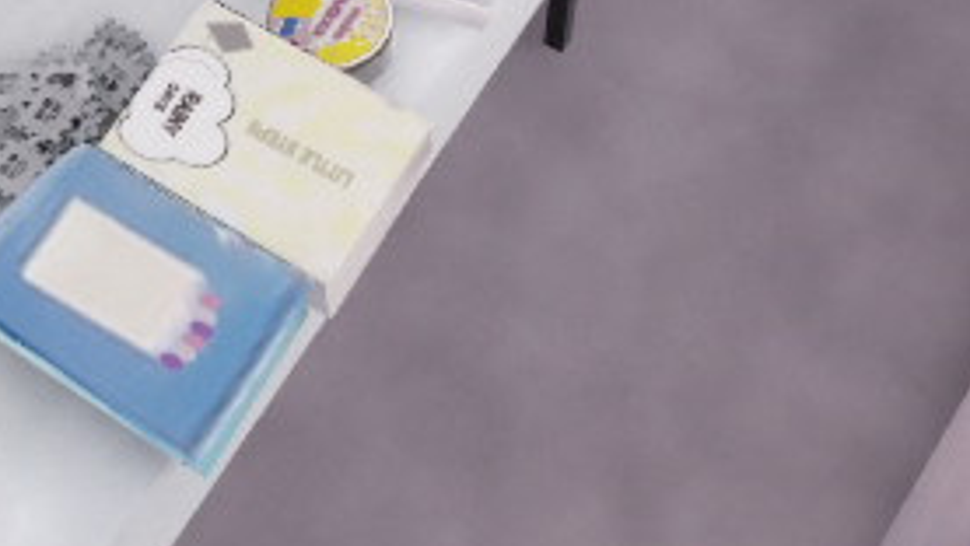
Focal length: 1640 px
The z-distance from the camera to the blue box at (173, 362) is 1.3 meters.
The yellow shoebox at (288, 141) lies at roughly 1.3 meters from the camera.
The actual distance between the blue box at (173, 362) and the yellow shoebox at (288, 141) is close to 0.2 meters.
